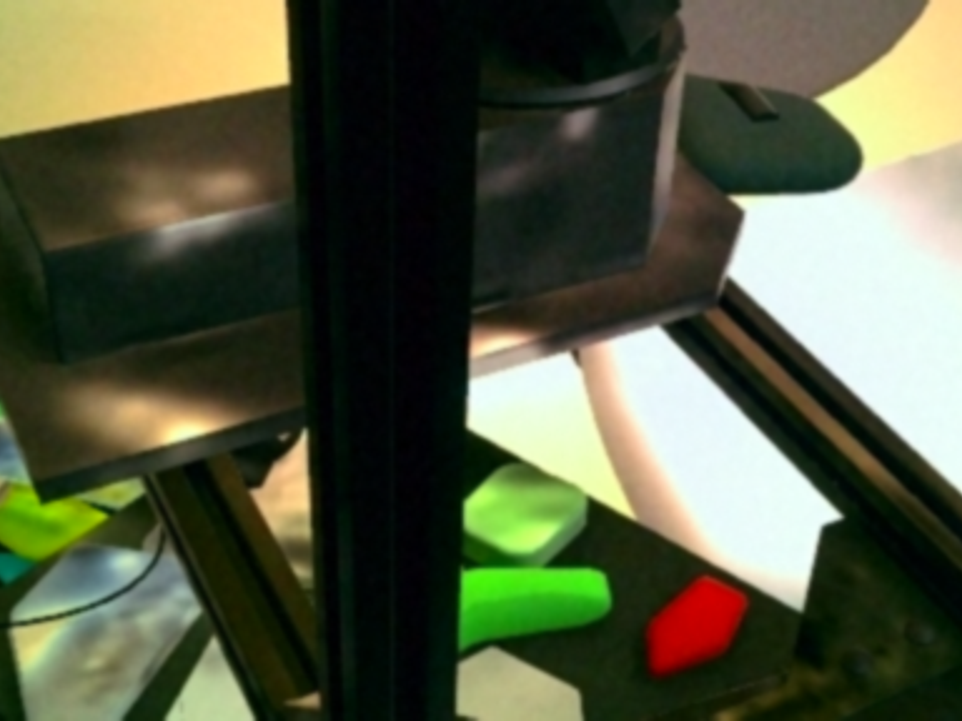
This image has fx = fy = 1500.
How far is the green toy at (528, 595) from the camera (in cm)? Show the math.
Real span ≈ 2.5 cm
Edge pixels: (522, 568), (536, 632)
Span in pixels = sqrt((536 - 522)^2 + (632 - 568)^2) = 66 px
Depth = focal length * real span / span in pixels = 1500 * 2.5 / 66 = 56.8 cm
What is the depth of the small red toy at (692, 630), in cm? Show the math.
Real span ≈ 2.6 cm
Edge pixels: (670, 605), (715, 655)
Span in pixels = sqrt((715 - 670)^2 + (655 - 605)^2) = 67 px
Depth = focal length * real span / span in pixels = 1500 * 2.6 / 67 = 58.2 cm
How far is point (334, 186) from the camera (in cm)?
19.9
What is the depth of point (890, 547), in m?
0.401
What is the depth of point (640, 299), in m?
0.448
